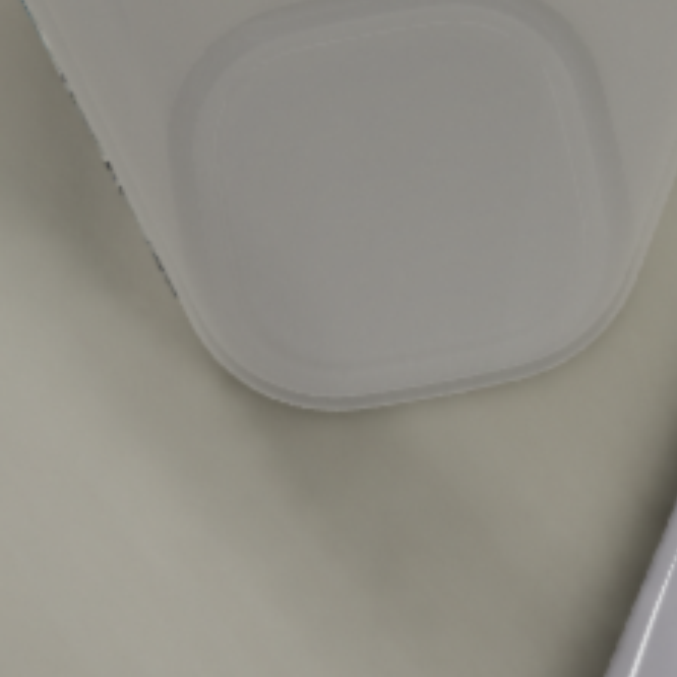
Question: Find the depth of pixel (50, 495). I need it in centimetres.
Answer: 23.3 centimetres

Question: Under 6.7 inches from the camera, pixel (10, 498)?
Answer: Nope

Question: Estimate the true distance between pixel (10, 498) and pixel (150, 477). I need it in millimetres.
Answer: 18 millimetres

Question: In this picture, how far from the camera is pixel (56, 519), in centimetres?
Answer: 23.2 centimetres

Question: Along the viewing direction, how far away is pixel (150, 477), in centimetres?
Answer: 23.3 centimetres

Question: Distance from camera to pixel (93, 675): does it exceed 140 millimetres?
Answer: Yep

